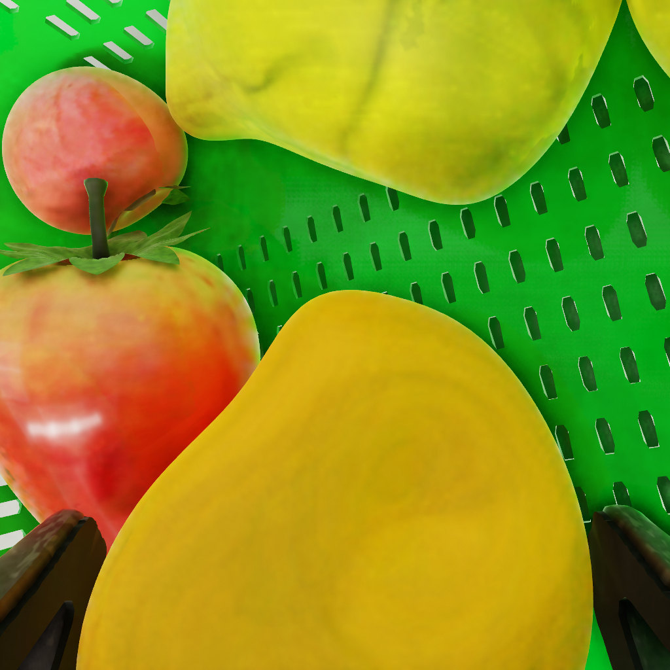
What is the distance between the camera and the spot at [189, 404] in inches?
roughly 4.0 inches
What is the distance between the camera and the spot at [557, 472] in inches?
roughly 3.3 inches
What is the distance between the camera and the spot at [19, 559] in inches?
roughly 3.1 inches
What is the distance between the camera and the spot at [299, 642] in inches?
roughly 2.5 inches
What is the distance between the camera and the spot at [153, 120] in inches?
roughly 5.0 inches
